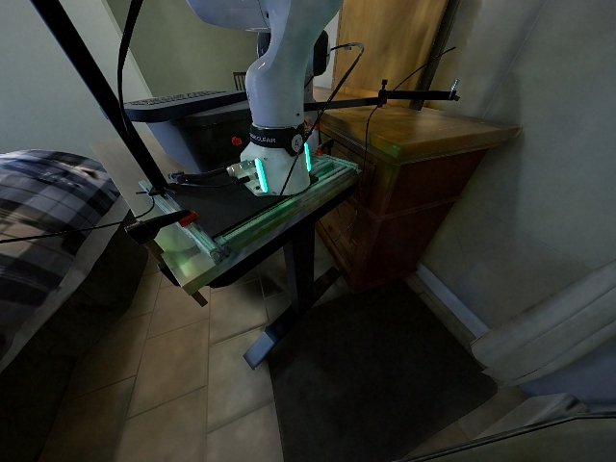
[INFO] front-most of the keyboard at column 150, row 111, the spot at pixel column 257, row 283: keyboard at column 150, row 111
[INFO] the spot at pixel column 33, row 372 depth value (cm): 63
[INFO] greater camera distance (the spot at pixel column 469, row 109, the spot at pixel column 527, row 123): spot at pixel column 469, row 109
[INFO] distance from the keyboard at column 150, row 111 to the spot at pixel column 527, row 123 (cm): 105
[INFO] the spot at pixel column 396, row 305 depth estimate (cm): 101
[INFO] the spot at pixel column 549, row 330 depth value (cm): 50
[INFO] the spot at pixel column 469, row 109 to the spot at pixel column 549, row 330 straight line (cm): 78
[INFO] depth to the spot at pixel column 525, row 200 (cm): 62
